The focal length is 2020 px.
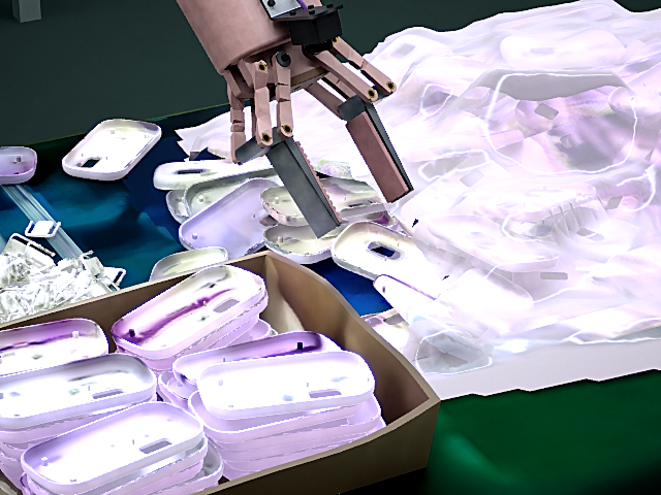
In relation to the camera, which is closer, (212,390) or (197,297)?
(212,390)

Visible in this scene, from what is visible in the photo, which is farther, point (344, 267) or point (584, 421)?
point (344, 267)

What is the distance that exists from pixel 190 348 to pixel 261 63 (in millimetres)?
215

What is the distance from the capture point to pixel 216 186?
4.348 feet

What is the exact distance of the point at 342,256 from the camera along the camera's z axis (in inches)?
49.12

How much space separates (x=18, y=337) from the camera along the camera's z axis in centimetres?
108.3

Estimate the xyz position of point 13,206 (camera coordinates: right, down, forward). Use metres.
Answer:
(-0.210, -0.027, 1.345)

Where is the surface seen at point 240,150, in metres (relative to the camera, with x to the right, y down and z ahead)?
(-0.054, -0.058, 1.209)

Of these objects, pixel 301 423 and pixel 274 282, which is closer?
pixel 301 423

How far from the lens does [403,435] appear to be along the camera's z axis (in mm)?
1012

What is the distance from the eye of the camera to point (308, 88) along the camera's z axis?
4.164 ft

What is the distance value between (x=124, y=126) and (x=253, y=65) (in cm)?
26.1

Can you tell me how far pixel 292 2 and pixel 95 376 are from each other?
0.31 meters

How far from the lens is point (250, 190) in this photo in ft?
4.35

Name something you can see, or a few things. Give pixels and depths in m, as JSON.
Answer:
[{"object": "loose plastic shell", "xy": [114, 135], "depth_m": 1.442}]

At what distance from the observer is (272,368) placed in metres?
1.04

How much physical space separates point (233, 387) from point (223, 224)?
282 millimetres

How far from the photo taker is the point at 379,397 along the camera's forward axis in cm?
107.2
